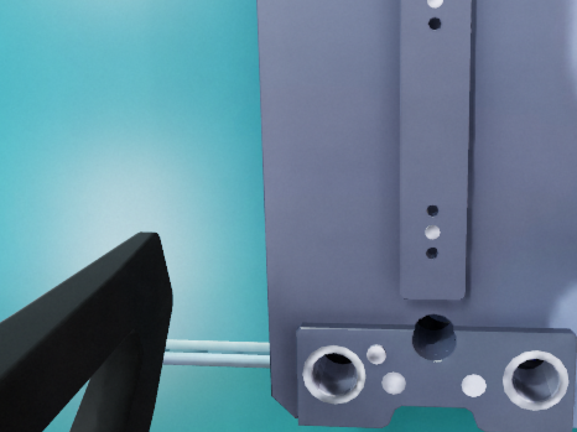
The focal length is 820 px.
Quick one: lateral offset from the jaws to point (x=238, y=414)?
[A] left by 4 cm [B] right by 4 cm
[A]
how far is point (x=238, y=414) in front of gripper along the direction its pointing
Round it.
3 cm
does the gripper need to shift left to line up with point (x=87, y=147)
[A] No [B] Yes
[B]
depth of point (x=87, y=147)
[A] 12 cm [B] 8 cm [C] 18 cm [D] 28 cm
[C]
